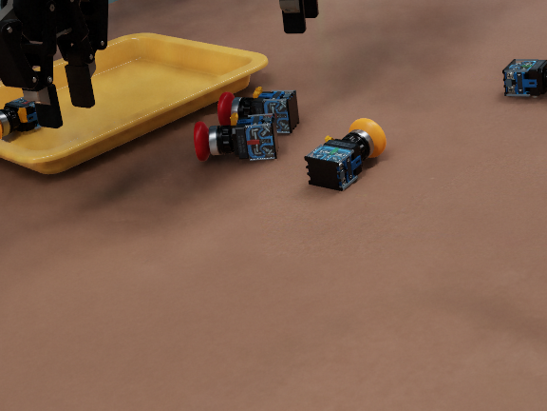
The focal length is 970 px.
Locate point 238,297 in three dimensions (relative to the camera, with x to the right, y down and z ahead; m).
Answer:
(-0.025, 0.067, 0.711)

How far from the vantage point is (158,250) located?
0.792 meters

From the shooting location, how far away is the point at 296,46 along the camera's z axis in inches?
48.83

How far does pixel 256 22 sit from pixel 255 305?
0.742m

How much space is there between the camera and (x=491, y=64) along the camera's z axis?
3.575 feet

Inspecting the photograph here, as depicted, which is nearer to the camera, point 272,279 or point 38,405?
point 38,405

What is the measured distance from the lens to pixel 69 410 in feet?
2.020

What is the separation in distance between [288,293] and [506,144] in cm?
30.2

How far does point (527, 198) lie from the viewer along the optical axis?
0.792 meters

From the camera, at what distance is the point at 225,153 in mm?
934

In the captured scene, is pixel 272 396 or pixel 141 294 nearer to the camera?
pixel 272 396

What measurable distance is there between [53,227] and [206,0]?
0.741m

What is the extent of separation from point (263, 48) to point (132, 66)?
170 mm

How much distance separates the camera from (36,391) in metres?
0.639

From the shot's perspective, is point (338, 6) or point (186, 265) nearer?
point (186, 265)

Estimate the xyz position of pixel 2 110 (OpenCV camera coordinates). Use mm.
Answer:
(-292, -102, 1046)

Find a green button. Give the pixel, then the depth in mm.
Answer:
(524,83), 977 mm

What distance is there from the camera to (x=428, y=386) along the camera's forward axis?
59.0 centimetres
